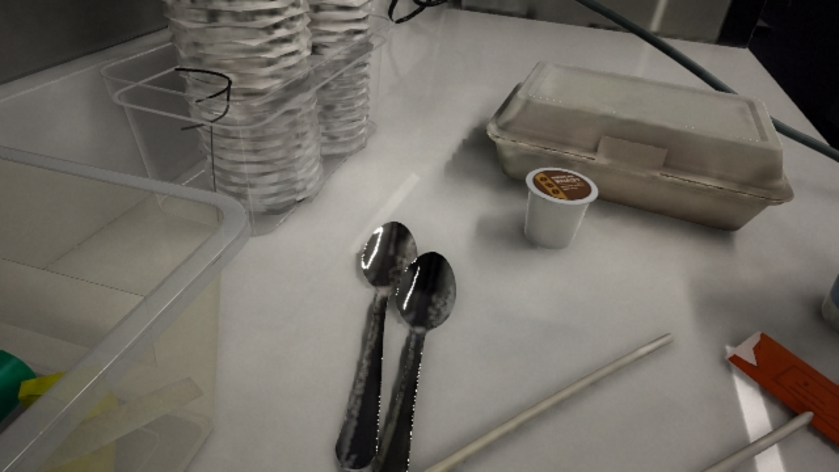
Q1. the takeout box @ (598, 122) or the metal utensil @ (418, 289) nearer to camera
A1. It's the metal utensil.

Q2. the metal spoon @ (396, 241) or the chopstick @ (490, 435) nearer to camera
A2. It's the chopstick.

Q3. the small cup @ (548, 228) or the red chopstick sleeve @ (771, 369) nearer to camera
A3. It's the red chopstick sleeve.

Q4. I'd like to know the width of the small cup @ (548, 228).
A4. I'd say 4.0 cm.

